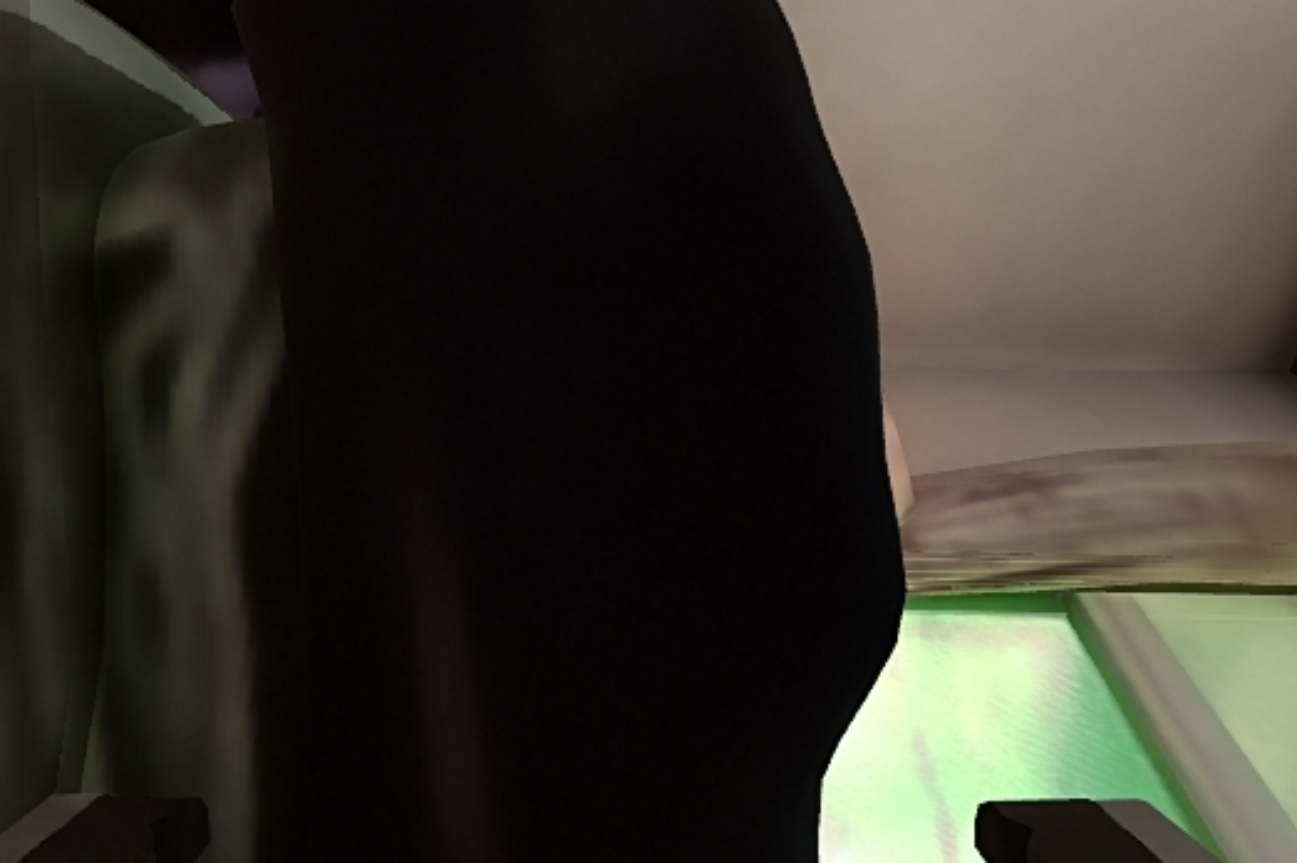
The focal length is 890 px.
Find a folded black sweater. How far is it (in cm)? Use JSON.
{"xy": [581, 804], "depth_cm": 8.8}
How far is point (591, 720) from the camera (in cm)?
8.6
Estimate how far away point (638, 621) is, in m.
0.083
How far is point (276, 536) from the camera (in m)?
0.132
